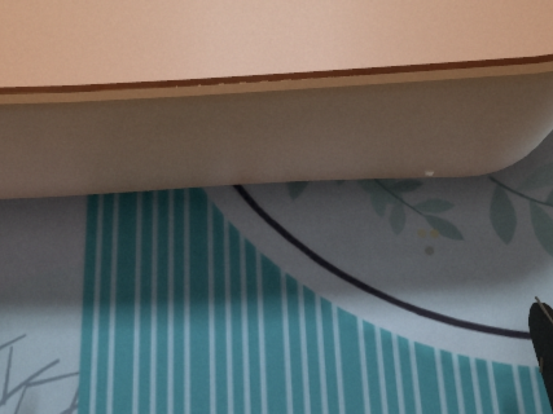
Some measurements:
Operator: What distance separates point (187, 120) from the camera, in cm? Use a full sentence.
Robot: The camera sees point (187, 120) at a depth of 11.1 cm.
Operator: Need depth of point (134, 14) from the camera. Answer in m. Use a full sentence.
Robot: Point (134, 14) is at a depth of 0.107 m.
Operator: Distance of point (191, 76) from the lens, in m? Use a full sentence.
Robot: From the lens, point (191, 76) is about 0.103 m away.
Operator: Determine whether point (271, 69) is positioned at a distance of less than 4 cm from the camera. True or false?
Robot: false
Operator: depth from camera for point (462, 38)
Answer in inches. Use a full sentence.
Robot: The distance between the lens and point (462, 38) is 4.1 in.
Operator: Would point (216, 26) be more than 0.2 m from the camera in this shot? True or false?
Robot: false
